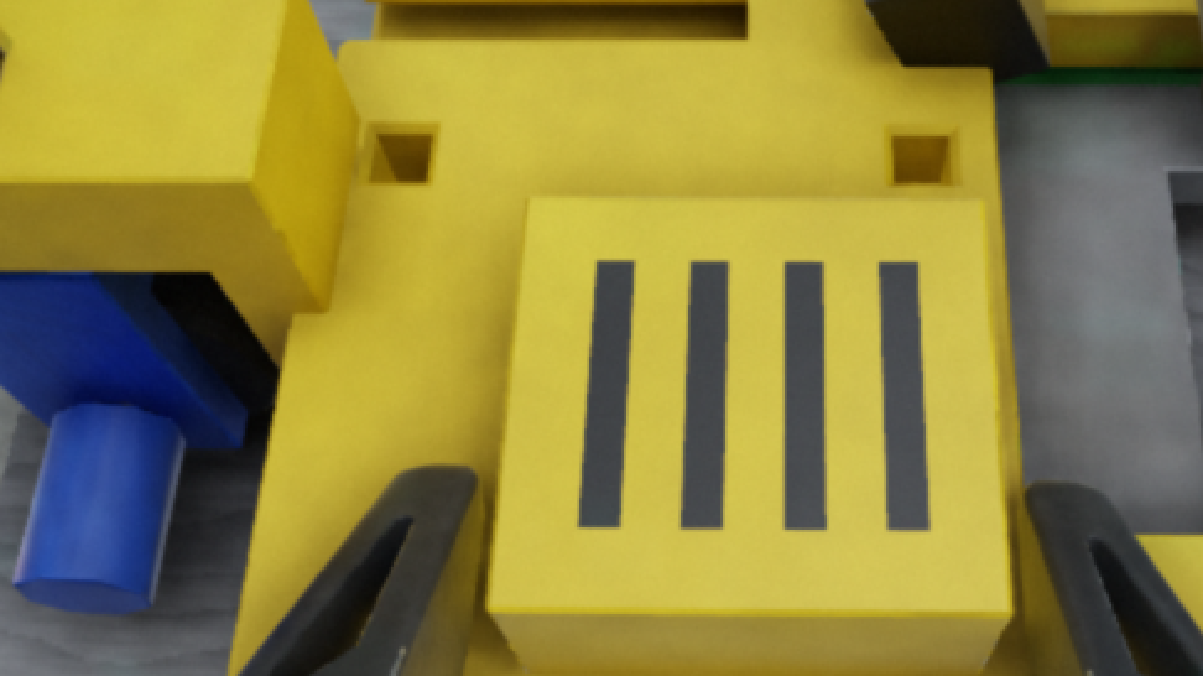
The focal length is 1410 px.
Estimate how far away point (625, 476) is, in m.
0.083
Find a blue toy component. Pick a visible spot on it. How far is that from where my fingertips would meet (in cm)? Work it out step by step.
Where the fingertips would meet: at (767, 479), depth: about 9.6 cm
Blue toy component: at (110, 538), depth: about 11.3 cm
Ahead = object depth - fingertip depth = 11.3 - 9.6 = 1.7 cm
Right of the fingertips: about -5.3 cm
Down from the fingertips: about 0.6 cm
Distance = sqrt(ahead^2 + right^2 + down^2) = sqrt(1.7^2 + (-5.3)^2 + 0.6^2) = 5.6 cm
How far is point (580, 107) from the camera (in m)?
0.114
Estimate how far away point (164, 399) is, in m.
0.119
